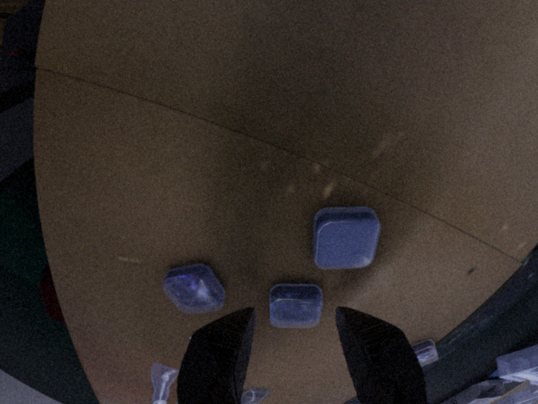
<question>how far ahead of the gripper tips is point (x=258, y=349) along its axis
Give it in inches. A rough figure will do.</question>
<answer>around 2 in</answer>
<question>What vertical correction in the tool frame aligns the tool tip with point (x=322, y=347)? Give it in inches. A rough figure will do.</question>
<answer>down: 3 in</answer>
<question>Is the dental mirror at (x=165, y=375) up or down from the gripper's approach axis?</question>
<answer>down</answer>
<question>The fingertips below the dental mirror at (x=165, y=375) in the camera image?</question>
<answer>no</answer>
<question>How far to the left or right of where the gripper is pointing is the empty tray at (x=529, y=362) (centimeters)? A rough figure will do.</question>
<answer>right: 33 cm</answer>
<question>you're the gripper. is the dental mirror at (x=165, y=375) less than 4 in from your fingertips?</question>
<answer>no</answer>
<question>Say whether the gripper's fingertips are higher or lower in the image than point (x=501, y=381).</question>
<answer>higher</answer>
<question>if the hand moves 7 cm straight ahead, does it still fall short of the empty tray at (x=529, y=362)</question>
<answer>no</answer>
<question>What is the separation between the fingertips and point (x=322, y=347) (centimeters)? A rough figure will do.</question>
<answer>around 9 cm</answer>
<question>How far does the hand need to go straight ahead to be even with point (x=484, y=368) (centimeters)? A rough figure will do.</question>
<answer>around 10 cm</answer>
